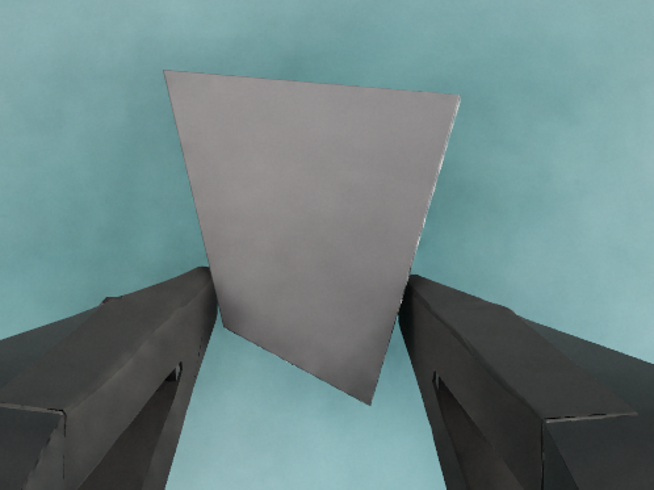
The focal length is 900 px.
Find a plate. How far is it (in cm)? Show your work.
Position in the image: (313, 267)
Endpoints: (288, 362), (312, 81)
Apparent span = sqrt((312 - 288)**2 + (362 - 81)**2) = 282 px
Physical span ~ 5.2 cm
Depth = focal length * physical span / apparent span = 900 * 5.2 / 282 = 16.6 cm
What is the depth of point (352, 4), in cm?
22.5
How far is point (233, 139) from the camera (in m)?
0.170
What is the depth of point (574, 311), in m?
0.200
